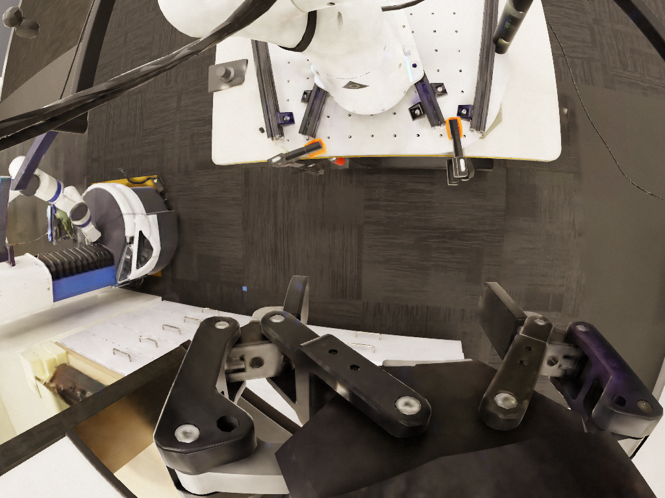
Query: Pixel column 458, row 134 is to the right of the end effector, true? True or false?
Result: true
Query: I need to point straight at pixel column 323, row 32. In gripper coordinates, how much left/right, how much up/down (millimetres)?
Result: 44mm left, 184mm up
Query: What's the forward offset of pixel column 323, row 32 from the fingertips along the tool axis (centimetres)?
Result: 19.5cm
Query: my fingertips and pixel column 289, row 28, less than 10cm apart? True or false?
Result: false
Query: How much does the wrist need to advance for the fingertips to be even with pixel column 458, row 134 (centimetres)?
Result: 38.9cm
